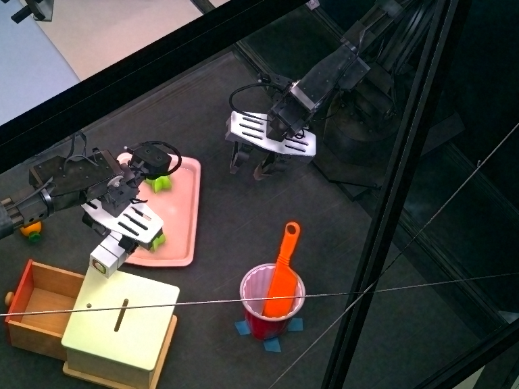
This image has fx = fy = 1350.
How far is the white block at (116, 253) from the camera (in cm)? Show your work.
Real size ≈ 4.9 cm
Endpoints: (105, 237), (123, 262)
Apparent size = √((123 - 105)² + (262 - 237)²) = 31 px
Depth = focal length · real size / apparent size = 1350 · 4.9 / 31 = 213.4 cm
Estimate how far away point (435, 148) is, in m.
2.382
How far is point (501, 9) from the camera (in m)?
2.230
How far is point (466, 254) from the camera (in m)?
2.295
